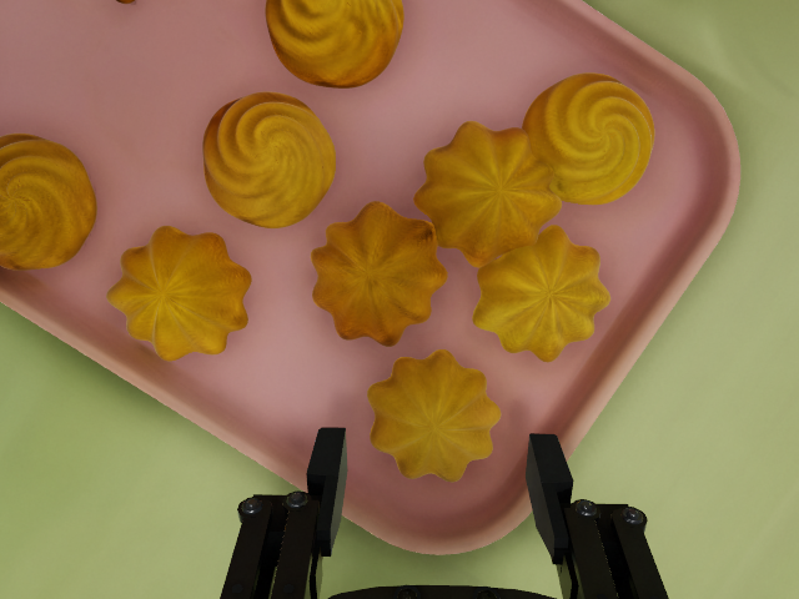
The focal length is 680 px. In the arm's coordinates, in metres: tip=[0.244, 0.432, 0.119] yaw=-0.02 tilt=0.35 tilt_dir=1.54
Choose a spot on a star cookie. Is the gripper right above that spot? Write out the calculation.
Star cookie: pixel (171, 296)
Going straight down, the gripper lands at: (433, 435)
Offset right in the image ≈ -0.080 m
Offset up in the image ≈ 0.039 m
Image right, in the arm's axes = (cos(yaw), sin(yaw)) = (cos(-0.02), sin(-0.02)) = (1.000, -0.020)
Image up, in the arm's axes = (-sin(yaw), cos(yaw)) = (0.020, 1.000)
Move = offset right × image right + offset up × image up = -0.080 × (1.000, -0.020) + 0.039 × (0.020, 1.000) = (-0.079, 0.041) m
Goal = tip + move = (0.244, 0.432) + (-0.079, 0.041) = (0.165, 0.473) m
Distance to move = √((-0.079)² + 0.041²) = 0.089 m
Lined up (within 0.02 m)? 0.089 ≥ 0.02, so no
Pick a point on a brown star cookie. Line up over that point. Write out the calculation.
Brown star cookie: pixel (393, 263)
Going straight down, the gripper lands at: (433, 435)
Offset right in the image ≈ -0.014 m
Offset up in the image ≈ 0.052 m
Image right, in the arm's axes = (cos(yaw), sin(yaw)) = (cos(-0.02), sin(-0.02)) = (1.000, -0.020)
Image up, in the arm's axes = (-sin(yaw), cos(yaw)) = (0.020, 1.000)
Move = offset right × image right + offset up × image up = -0.014 × (1.000, -0.020) + 0.052 × (0.020, 1.000) = (-0.013, 0.052) m
Goal = tip + move = (0.244, 0.432) + (-0.013, 0.052) = (0.231, 0.484) m
Distance to move = √((-0.013)² + 0.052²) = 0.054 m
Lined up before moving (within 0.02 m)? 0.054 ≥ 0.02, so no
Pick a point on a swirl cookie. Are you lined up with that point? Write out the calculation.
Swirl cookie: pixel (272, 180)
Going straight down, the gripper lands at: (433, 435)
Offset right in the image ≈ -0.051 m
Offset up in the image ≈ 0.075 m
Image right, in the arm's axes = (cos(yaw), sin(yaw)) = (cos(-0.02), sin(-0.02)) = (1.000, -0.020)
Image up, in the arm's axes = (-sin(yaw), cos(yaw)) = (0.020, 1.000)
Move = offset right × image right + offset up × image up = -0.051 × (1.000, -0.020) + 0.075 × (0.020, 1.000) = (-0.049, 0.076) m
Goal = tip + move = (0.244, 0.432) + (-0.049, 0.076) = (0.195, 0.508) m
Distance to move = √((-0.049)² + 0.076²) = 0.090 m
Lined up (within 0.02 m)? 0.090 ≥ 0.02, so no
